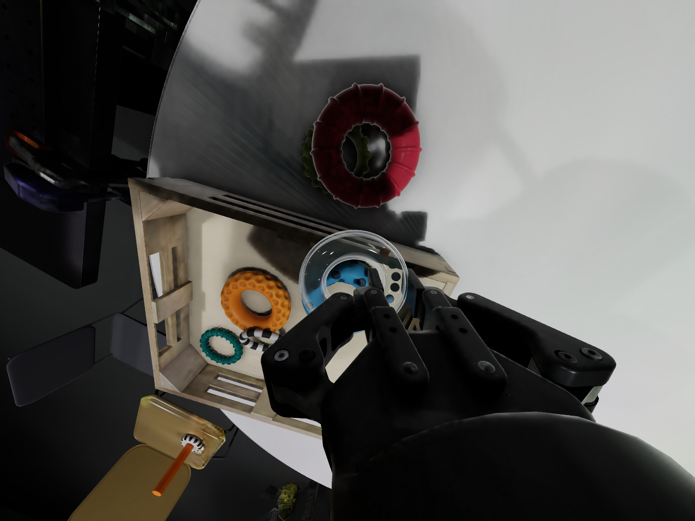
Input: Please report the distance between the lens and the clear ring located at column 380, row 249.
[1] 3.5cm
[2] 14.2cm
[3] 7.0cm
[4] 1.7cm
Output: 2
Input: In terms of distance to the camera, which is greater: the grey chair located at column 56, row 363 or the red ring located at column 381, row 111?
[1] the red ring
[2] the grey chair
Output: 2
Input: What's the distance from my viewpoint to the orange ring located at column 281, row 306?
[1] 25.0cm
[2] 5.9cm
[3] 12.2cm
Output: 1
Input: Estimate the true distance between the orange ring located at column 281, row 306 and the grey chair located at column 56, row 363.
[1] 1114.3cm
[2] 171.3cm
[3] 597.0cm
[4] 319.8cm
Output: 2
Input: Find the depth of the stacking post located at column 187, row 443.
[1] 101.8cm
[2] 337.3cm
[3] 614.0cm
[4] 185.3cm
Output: 1
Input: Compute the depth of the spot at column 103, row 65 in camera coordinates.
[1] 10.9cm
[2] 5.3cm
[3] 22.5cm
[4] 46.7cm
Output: 3
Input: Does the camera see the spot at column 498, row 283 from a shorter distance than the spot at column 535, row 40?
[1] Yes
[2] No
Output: 2
